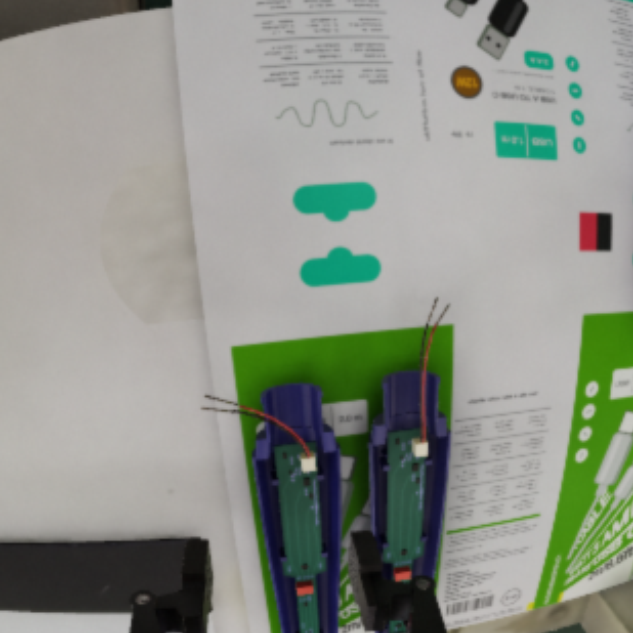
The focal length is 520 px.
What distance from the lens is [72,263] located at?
0.208 m

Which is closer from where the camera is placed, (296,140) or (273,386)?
(296,140)

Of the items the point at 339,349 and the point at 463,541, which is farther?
the point at 463,541

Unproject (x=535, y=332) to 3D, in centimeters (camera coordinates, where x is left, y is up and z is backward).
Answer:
(-10.7, -0.5, -24.2)

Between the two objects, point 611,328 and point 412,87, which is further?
point 611,328

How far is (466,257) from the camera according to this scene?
0.750 ft

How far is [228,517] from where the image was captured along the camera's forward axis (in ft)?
0.806

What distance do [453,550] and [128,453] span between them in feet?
0.606

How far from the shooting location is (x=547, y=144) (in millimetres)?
222

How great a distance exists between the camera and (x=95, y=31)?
0.187m

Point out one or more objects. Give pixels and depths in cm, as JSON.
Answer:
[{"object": "circuit board shell", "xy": [406, 480], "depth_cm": 23.7}]

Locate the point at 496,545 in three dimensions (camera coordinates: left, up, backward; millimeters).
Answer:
(-108, -129, -271)

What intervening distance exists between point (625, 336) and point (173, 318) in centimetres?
23.1

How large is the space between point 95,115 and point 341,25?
0.108m

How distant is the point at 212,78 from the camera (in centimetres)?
19.7

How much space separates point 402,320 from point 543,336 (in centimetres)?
7.5

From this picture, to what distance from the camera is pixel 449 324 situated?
23.5 centimetres

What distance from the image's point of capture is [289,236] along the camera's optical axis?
0.709ft
